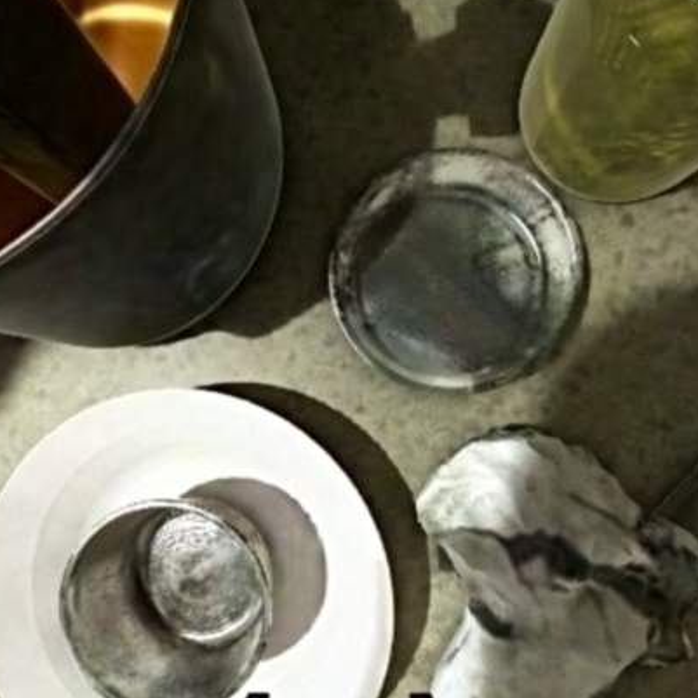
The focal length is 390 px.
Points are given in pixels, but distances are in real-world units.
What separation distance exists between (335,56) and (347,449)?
23.8 cm

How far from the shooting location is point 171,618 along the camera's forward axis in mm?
219

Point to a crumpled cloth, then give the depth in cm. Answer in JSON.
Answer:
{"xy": [521, 665], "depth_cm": 16.0}

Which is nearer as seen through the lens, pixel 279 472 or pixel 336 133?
pixel 279 472

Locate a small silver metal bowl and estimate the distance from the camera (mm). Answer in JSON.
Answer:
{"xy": [155, 615], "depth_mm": 220}

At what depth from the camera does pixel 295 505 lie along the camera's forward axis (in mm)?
225

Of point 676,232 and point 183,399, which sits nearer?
point 183,399

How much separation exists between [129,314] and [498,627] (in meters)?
0.23

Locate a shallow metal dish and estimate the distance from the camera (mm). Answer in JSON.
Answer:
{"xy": [449, 228], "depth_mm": 243}

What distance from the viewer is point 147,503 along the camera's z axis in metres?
0.19

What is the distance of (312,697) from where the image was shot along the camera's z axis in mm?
196

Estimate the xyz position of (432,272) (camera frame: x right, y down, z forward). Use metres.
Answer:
(0.049, -0.041, 0.240)

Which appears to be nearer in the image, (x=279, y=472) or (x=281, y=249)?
(x=279, y=472)

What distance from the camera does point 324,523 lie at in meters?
0.21

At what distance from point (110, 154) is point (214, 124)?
0.166ft

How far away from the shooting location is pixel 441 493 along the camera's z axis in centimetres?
19.0

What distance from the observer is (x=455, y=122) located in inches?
9.92

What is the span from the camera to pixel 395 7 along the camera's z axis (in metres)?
0.26

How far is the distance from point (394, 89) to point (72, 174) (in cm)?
18.5

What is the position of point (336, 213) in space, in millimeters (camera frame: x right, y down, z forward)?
(-8, -78, 250)
